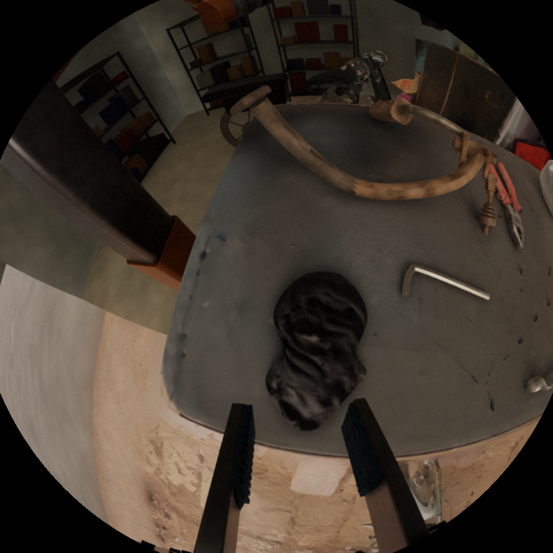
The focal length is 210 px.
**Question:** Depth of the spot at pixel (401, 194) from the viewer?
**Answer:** Around 19.2cm

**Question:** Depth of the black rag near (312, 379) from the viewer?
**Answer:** Around 14.0cm

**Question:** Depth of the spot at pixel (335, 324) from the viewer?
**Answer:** Around 15.0cm

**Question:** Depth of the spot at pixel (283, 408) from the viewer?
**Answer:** Around 14.8cm

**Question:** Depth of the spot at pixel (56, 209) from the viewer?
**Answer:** Around 21.2cm

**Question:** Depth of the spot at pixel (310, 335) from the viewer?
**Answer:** Around 14.6cm

